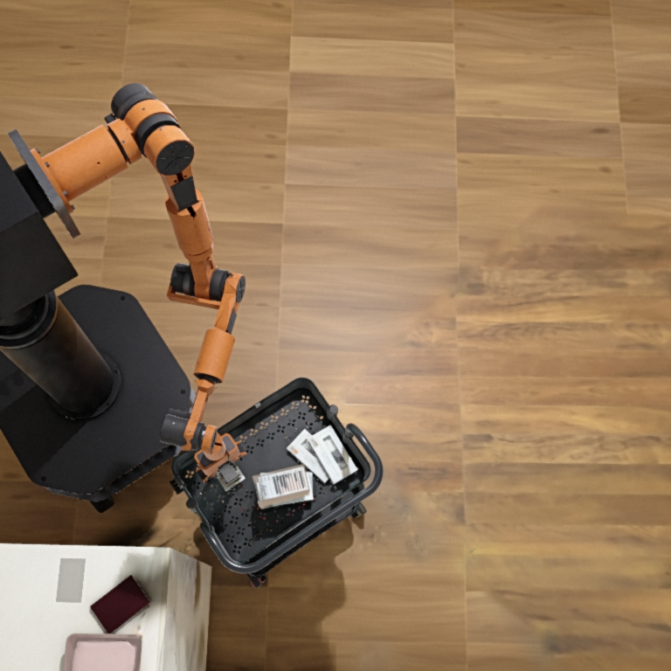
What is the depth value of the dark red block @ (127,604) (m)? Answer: From the viewpoint of this photo, the dark red block @ (127,604) is 1.91 metres away.
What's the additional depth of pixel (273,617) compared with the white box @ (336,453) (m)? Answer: Measured from the camera, pixel (273,617) sits behind the white box @ (336,453) by 0.53 metres.
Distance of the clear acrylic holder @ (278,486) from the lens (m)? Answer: The estimated depth of the clear acrylic holder @ (278,486) from the camera is 1.91 metres.
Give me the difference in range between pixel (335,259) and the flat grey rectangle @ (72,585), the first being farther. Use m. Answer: Pixel (335,259) is more remote from the camera than the flat grey rectangle @ (72,585) by 0.99 metres.
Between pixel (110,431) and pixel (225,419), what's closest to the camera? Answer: Depth-wise, of pixel (110,431) and pixel (225,419), the nearer is pixel (110,431).
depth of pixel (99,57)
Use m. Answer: The depth at pixel (99,57) is 3.10 metres.
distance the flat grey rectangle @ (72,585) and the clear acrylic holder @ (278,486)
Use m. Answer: From the flat grey rectangle @ (72,585) to the clear acrylic holder @ (278,486) it is 0.49 metres.
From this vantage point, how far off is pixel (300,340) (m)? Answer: Pixel (300,340) appears at a camera distance of 2.83 metres.
